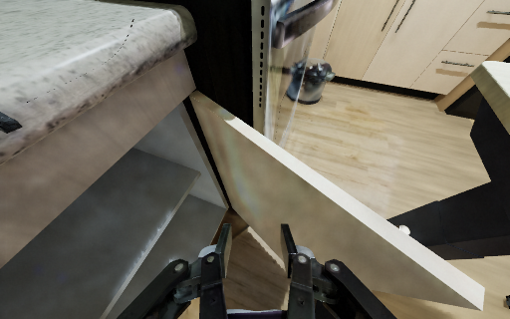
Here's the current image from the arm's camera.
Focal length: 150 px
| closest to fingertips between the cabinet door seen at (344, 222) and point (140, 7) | The cabinet door seen at (344, 222). |
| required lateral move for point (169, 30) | Left. |
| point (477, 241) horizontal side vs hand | Right. |
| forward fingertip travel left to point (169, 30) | 5.8 cm. |
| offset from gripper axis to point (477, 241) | 31.2 cm right; 5.8 cm down. |
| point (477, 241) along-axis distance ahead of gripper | 5.6 cm. |
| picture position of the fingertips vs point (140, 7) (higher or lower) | Lower. |
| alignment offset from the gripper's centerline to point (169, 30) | 9.4 cm left; 20.3 cm up. |
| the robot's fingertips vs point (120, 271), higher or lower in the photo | Higher. |
